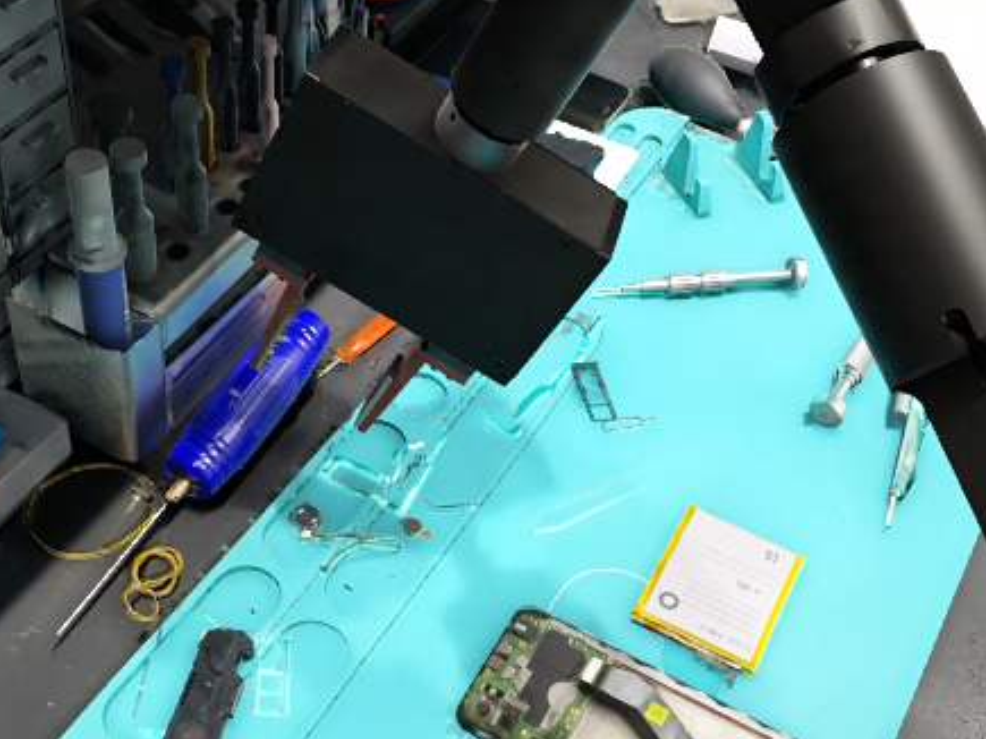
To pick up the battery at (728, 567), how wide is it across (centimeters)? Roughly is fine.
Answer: 6
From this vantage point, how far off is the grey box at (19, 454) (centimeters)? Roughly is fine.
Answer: 65
